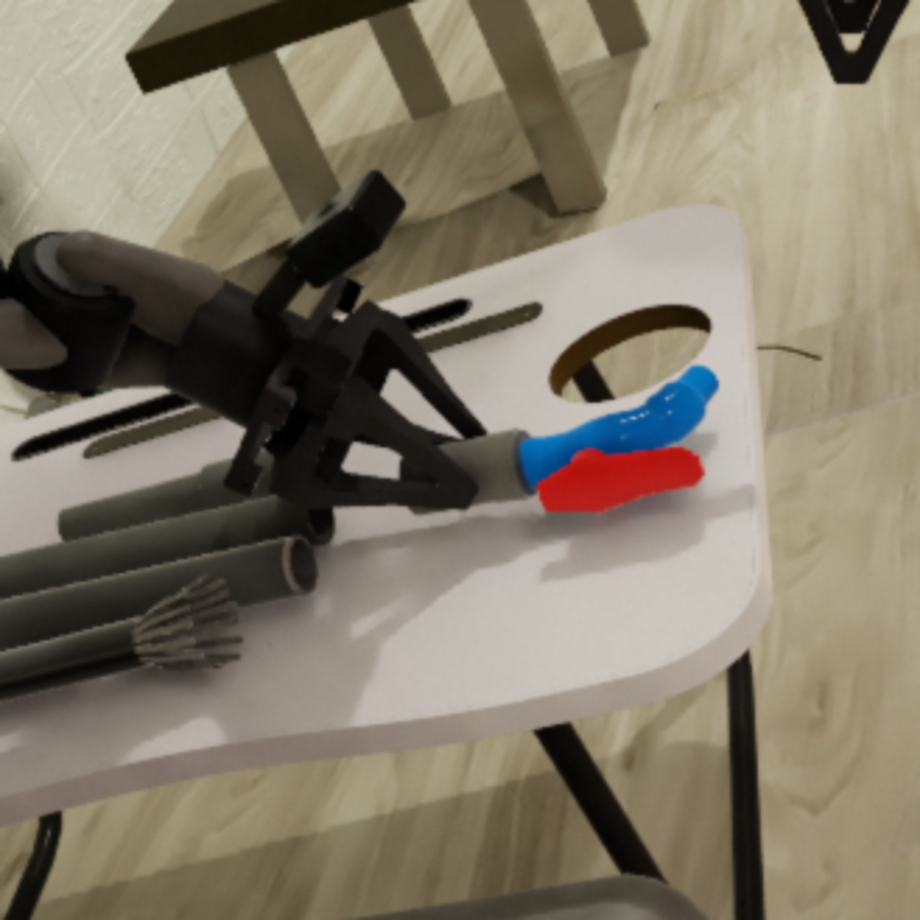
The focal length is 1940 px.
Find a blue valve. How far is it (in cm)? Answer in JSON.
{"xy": [613, 460], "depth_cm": 81.6}
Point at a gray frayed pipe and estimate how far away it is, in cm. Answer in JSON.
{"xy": [82, 661], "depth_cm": 87.4}
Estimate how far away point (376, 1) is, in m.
1.801
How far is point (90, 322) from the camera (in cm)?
82.6
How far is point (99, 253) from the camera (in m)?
0.832
